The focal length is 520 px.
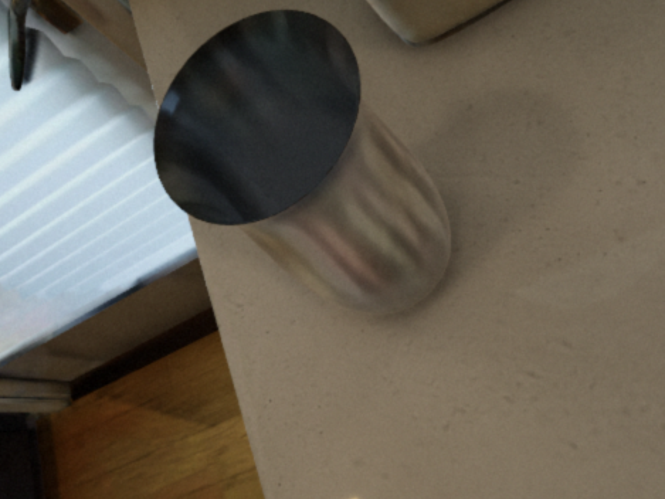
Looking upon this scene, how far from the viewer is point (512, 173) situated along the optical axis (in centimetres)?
29.4

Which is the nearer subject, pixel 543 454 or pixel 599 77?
pixel 543 454

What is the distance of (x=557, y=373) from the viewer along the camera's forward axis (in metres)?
0.258

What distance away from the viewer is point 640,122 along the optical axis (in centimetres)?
27.7

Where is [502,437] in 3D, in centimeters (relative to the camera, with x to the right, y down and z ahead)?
(8.3, 9.2, 25.9)

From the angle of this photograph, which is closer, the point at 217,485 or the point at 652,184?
the point at 652,184

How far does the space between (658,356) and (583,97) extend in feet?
0.462

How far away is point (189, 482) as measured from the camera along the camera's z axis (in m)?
1.312

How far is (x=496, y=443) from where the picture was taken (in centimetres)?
25.9

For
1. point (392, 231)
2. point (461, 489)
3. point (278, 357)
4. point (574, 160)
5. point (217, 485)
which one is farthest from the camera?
point (217, 485)

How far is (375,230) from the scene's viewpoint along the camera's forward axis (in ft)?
0.648

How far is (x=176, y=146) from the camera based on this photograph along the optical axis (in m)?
0.182

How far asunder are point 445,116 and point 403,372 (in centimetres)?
15.5

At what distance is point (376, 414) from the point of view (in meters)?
0.284

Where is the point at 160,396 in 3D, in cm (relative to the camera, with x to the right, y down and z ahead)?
(-47.9, 40.8, 141.5)

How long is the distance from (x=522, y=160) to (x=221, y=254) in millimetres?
198

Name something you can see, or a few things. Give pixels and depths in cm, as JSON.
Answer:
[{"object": "metallic tumbler", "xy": [316, 194], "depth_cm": 15.8}]

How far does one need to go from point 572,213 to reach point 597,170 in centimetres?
2.6
